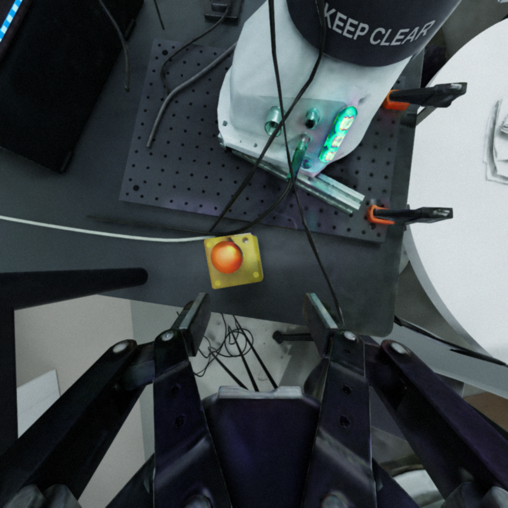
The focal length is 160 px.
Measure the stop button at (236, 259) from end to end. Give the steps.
Real size ≈ 7.5 cm
Endpoints: (207, 264), (260, 255)
Apparent size = sqrt((260 - 207)^2 + (264 - 255)^2) = 54 px
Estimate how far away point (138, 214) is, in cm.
27.7
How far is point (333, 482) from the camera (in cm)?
3.2
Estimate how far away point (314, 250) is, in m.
0.177
